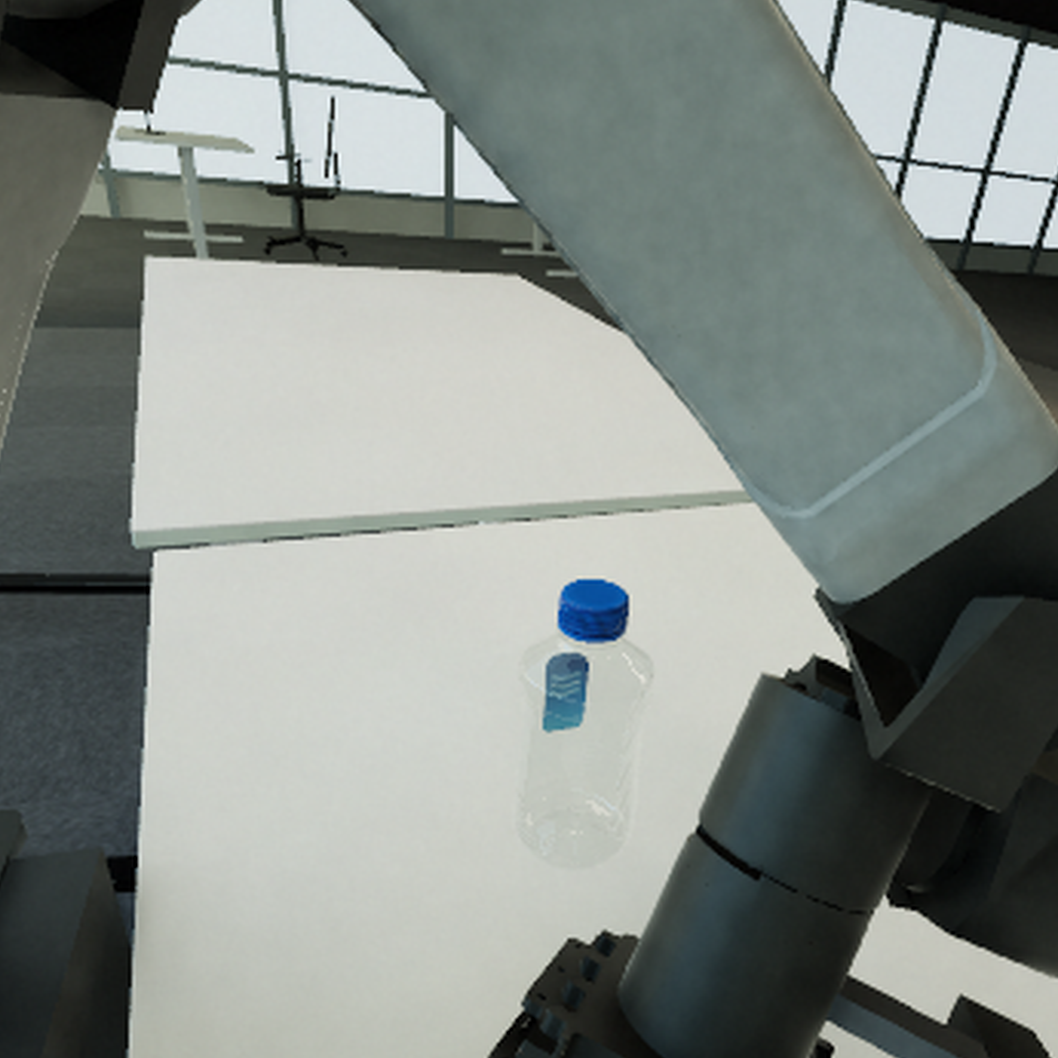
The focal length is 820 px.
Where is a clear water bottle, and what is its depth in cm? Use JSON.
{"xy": [587, 734], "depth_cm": 36.9}
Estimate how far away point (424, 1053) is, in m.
0.330
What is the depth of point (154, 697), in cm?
50.1
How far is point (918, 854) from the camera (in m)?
0.241
